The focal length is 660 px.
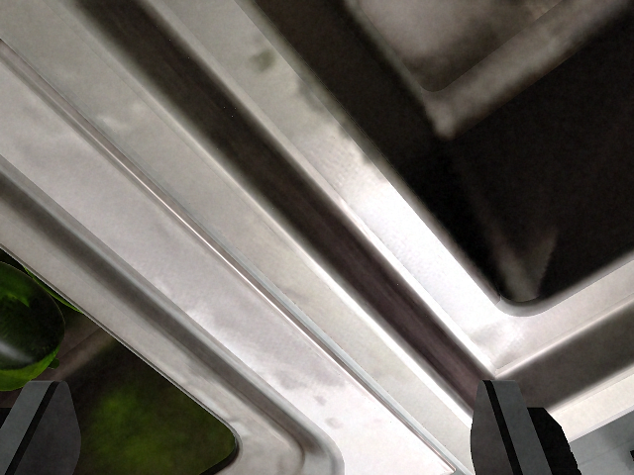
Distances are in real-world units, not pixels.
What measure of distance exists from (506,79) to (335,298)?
0.841 feet

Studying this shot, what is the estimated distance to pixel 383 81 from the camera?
401 mm

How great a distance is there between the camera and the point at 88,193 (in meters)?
0.24

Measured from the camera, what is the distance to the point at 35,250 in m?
0.26

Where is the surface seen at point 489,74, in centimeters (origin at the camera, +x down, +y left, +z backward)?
(-11.1, -11.8, -44.7)

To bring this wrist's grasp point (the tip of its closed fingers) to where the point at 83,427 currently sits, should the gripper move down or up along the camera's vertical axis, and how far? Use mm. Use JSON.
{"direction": "down", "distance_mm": 106}

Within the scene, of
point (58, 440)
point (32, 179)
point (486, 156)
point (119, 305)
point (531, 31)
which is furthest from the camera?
point (531, 31)

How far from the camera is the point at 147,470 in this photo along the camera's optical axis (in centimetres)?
37.3

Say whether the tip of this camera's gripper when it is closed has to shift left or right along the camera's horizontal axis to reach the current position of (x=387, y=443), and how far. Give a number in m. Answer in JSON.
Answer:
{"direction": "right", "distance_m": 0.042}

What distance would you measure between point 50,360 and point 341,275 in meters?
0.33

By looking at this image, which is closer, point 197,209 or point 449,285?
point 197,209

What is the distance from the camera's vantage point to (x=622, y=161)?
31.6 cm

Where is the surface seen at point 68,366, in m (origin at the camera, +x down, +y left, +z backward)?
(0.112, 0.215, -0.567)

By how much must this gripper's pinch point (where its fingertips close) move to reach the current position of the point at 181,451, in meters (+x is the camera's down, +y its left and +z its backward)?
(0.084, 0.066, -0.217)

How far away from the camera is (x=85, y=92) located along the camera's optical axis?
0.715 feet

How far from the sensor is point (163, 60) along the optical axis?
22.2 cm

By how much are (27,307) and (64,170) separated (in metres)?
0.29

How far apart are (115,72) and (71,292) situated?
100 mm

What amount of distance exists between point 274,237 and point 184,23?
82 millimetres

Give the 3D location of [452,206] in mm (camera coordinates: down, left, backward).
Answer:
(-16, -67, -327)

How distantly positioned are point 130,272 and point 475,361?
0.519 feet

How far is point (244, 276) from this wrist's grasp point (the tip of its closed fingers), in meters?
0.11

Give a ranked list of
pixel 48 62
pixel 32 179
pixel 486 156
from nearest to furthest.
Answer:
pixel 48 62
pixel 32 179
pixel 486 156

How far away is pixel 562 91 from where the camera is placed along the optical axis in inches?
15.77

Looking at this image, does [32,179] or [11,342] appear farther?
[11,342]

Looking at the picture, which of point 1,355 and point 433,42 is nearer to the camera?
point 433,42

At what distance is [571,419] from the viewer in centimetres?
29.6
